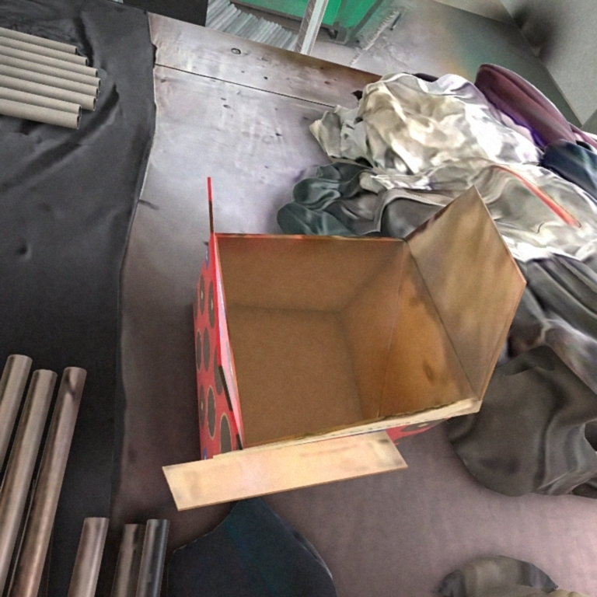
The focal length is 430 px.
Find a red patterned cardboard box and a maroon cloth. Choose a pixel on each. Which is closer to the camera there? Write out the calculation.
Red patterned cardboard box: at (364, 319), depth ≈ 34.9 cm
Maroon cloth: at (542, 127), depth ≈ 46.8 cm
Depths: 34.9 < 46.8
Closer to the camera: red patterned cardboard box
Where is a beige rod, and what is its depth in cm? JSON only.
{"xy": [12, 54], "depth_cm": 41.4}
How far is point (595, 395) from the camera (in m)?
0.283
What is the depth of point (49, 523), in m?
0.225
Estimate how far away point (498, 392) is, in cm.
32.5
